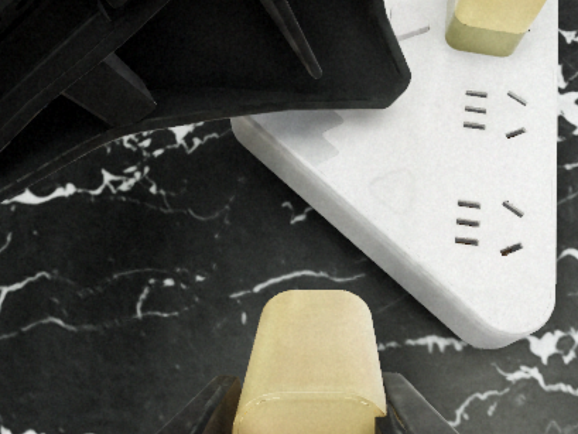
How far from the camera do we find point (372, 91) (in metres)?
0.156

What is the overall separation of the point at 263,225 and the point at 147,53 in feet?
0.348

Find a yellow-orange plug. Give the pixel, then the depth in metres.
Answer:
(280, 430), 0.089 metres

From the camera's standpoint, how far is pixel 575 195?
0.194 metres

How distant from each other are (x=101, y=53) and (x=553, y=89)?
150 mm

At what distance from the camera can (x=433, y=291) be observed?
0.164m

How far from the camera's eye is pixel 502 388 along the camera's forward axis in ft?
0.571

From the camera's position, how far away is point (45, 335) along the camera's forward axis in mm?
221

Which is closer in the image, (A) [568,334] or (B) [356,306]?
(B) [356,306]

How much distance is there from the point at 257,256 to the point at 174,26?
11.0 centimetres

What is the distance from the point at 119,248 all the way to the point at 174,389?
67 mm

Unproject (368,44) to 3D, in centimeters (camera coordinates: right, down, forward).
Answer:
(2.2, -4.7, 14.6)

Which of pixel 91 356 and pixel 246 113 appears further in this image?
pixel 91 356

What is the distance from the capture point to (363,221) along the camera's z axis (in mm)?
167

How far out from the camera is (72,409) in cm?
20.6

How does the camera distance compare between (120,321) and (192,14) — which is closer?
(192,14)

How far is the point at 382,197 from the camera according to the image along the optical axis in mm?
167

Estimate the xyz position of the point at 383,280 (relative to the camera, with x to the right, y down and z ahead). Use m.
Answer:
(0.037, 0.025, 0.198)
